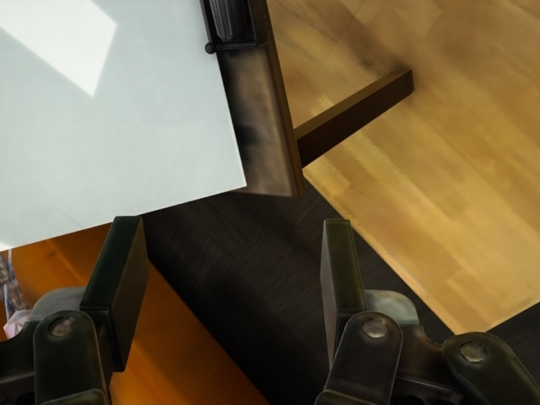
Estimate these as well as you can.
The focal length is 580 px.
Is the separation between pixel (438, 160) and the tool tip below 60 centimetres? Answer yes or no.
yes
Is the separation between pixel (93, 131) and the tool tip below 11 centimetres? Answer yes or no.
no
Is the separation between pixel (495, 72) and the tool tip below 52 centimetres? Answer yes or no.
yes
